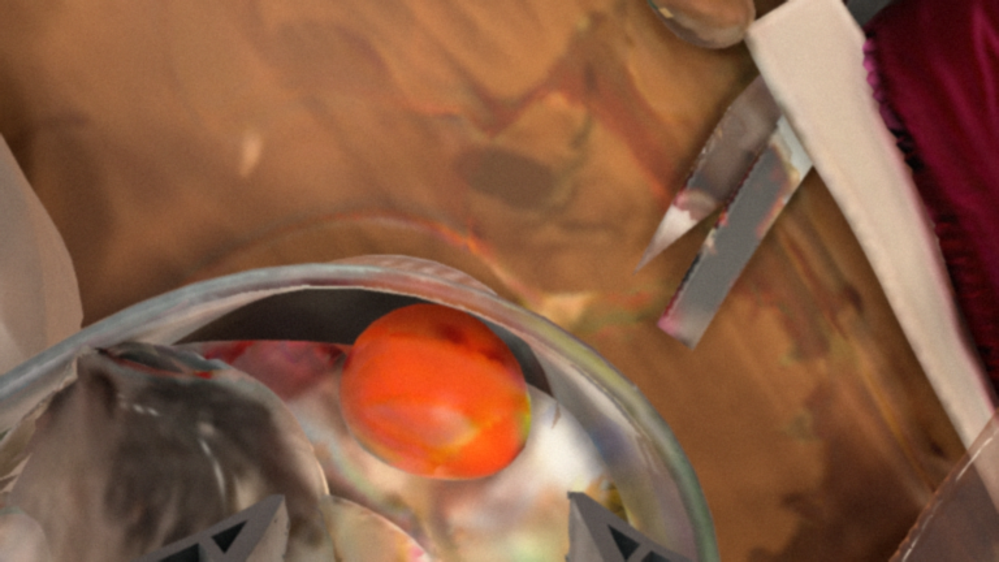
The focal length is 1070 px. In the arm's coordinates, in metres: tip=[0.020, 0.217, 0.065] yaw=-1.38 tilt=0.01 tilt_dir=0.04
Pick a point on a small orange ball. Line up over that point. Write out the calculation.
Small orange ball: pixel (449, 363)
Going straight down, the gripper lands at: (434, 421)
Offset right in the picture ≈ 0.002 m
Offset up in the picture ≈ 0.008 m
Picture right, in the arm's axes = (cos(yaw), sin(yaw)) = (cos(-1.38), sin(-1.38)) = (0.190, -0.982)
Picture up, in the arm's axes = (-sin(yaw), cos(yaw)) = (0.982, 0.190)
Move = offset right * picture right + offset up * picture up = 0.002 * (0.190, -0.982) + 0.008 * (0.982, 0.190) = (0.008, 0.000) m
Target = tip + move = (0.020, 0.217) + (0.008, 0.000) = (0.028, 0.217) m
Length of the move = sqrt(0.008^2 + 0.000^2) = 0.008 m
Lined up before moving (within 0.02 m)? 0.008 < 0.02, so yes
